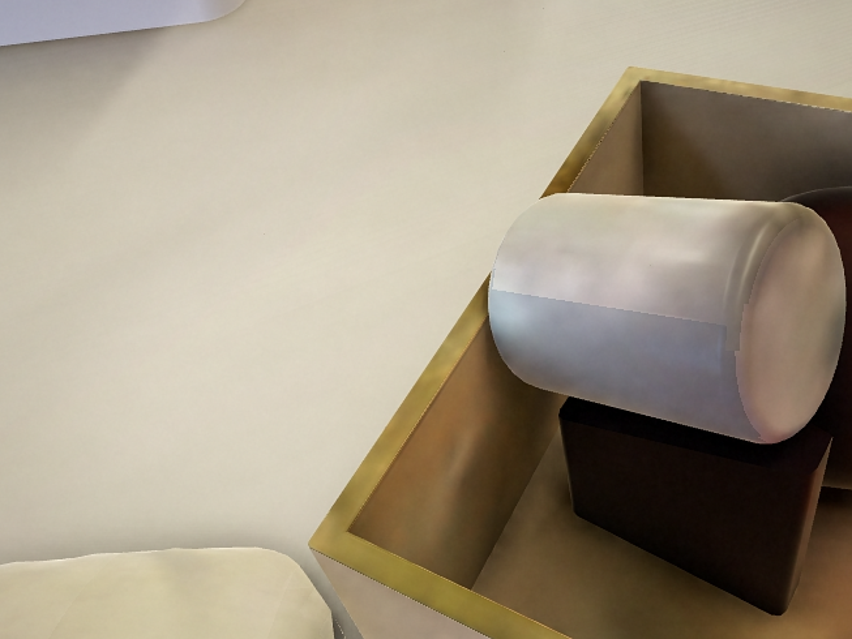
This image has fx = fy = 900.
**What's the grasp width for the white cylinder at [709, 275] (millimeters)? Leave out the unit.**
33

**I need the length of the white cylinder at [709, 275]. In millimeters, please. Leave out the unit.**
54

